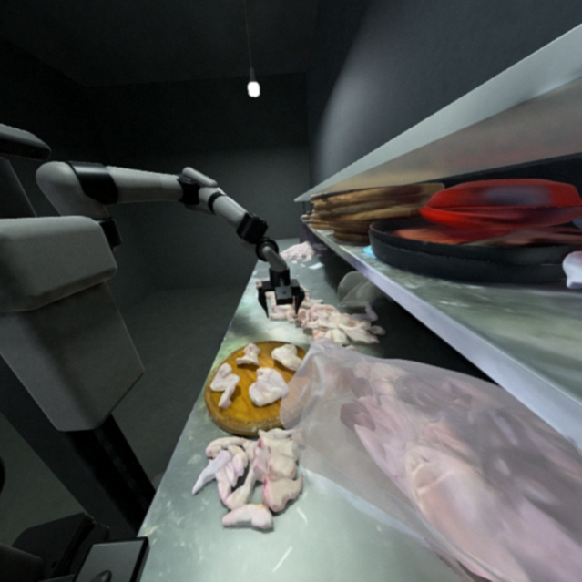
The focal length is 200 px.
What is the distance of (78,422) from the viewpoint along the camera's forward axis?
0.406 metres

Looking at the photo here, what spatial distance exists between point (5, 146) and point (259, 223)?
0.408 m

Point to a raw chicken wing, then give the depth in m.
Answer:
(267,379), 0.497 m

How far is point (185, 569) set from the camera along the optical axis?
269mm

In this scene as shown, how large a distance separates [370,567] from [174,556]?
0.853 feet

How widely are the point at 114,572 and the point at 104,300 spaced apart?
1.489 feet

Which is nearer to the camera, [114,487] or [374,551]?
[374,551]

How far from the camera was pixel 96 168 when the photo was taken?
44.3cm

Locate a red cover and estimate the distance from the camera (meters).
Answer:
(525, 193), 0.282 meters

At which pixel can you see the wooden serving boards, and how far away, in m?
(336, 197), 0.495 m

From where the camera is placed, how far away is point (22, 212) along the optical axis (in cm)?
33.3

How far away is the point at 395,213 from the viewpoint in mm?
459

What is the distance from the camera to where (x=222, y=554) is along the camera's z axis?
27.9cm

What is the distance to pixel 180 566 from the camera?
0.890 ft

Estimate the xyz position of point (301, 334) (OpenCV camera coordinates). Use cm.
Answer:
(4.0, 15.7, 74.0)

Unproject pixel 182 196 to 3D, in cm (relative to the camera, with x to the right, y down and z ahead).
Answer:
(-31.2, -27.3, 58.8)

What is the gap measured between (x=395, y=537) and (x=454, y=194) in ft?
1.695

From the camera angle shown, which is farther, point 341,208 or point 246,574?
point 341,208

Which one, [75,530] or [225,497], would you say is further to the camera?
[225,497]

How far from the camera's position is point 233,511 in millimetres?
310
